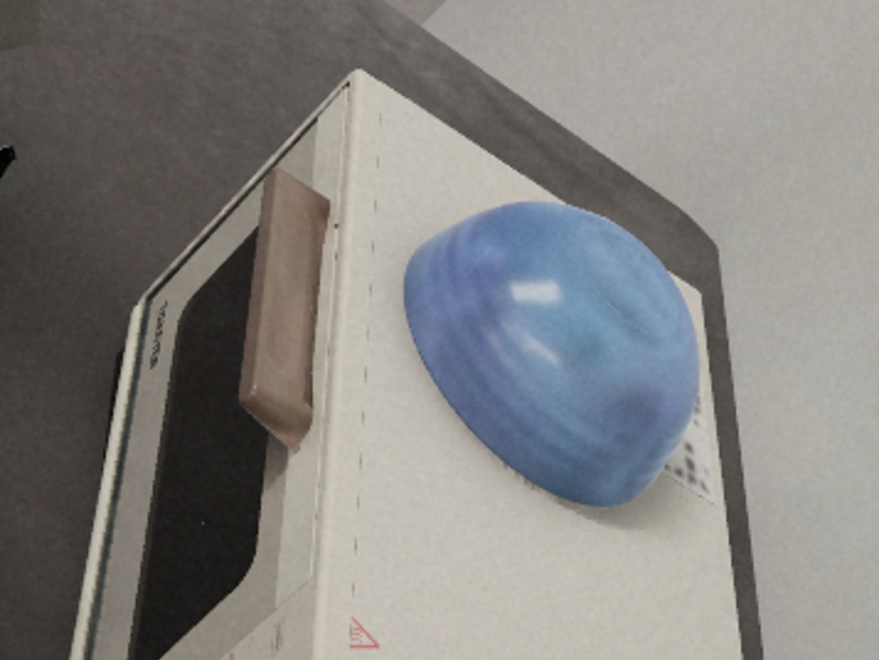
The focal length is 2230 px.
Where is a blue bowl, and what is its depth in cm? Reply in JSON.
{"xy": [513, 355], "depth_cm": 83.7}
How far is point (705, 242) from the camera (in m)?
1.550
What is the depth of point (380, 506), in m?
0.784
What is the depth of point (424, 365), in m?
0.855
